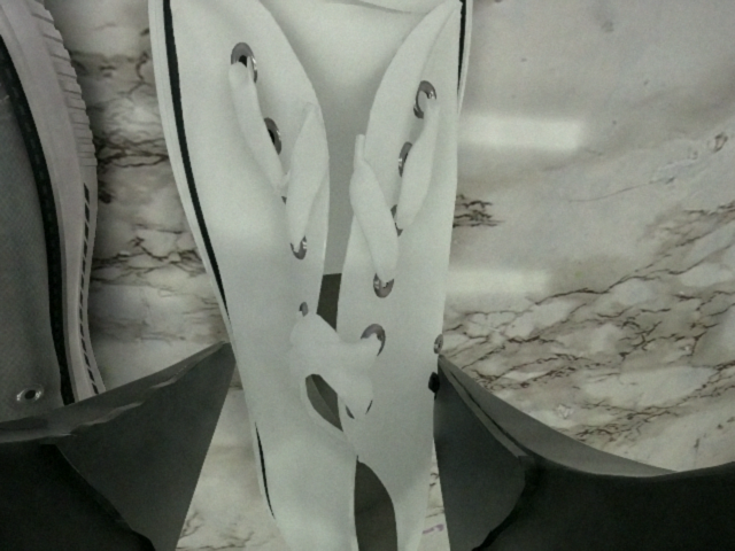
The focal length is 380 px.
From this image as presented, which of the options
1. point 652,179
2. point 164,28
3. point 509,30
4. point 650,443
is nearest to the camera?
point 164,28

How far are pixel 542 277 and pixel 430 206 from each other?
3.76 inches

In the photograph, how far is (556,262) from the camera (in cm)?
17.6

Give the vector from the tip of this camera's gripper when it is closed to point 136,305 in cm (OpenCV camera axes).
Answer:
(-8.3, -1.3, 2.2)

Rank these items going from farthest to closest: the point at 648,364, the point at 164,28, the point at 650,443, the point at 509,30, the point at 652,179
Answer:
the point at 650,443 > the point at 648,364 > the point at 652,179 > the point at 509,30 > the point at 164,28

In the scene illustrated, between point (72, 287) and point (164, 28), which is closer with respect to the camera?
point (164, 28)

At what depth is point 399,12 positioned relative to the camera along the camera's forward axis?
9.3 cm

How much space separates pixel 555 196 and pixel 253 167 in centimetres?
12.8

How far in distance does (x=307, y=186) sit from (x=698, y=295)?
0.692ft

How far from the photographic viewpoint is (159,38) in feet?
0.320

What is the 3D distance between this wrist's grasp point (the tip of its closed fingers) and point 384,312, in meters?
0.037

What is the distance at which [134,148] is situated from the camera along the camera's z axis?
0.137m

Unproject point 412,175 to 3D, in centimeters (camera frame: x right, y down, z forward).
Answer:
(1.2, -2.6, 9.7)

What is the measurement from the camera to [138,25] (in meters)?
0.125

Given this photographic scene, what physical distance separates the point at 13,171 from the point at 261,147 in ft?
0.235

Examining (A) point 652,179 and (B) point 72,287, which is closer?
(B) point 72,287

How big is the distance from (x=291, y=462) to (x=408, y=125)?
0.117m

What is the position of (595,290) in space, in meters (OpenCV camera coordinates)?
(0.110, 0.007, 0.184)

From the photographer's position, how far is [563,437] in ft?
0.255

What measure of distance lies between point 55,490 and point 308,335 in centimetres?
5.2

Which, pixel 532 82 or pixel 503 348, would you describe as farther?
pixel 503 348

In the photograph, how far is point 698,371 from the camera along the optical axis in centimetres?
21.1

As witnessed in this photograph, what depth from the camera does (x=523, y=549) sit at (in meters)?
0.071

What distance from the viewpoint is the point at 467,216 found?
0.533ft

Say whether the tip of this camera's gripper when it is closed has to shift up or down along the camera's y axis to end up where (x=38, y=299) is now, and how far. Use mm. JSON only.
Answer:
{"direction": "up", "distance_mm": 18}

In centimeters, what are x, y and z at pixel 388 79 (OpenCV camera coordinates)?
(0.5, -4.7, 9.1)

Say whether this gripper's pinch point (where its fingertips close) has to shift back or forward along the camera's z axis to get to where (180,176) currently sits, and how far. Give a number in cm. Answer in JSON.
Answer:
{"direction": "back", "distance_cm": 2.4}
